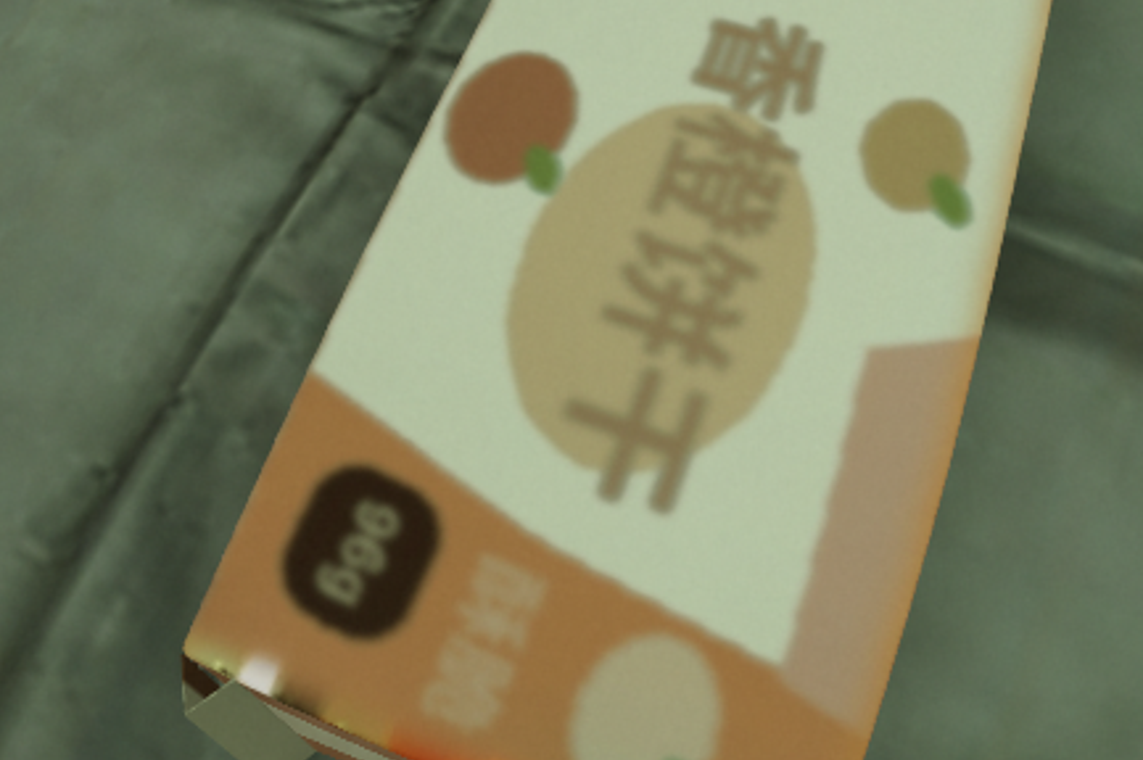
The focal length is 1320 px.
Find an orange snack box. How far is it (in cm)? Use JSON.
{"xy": [579, 610], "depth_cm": 16.2}
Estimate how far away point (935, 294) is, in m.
0.179
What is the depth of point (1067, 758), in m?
0.194
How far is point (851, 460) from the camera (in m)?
0.168
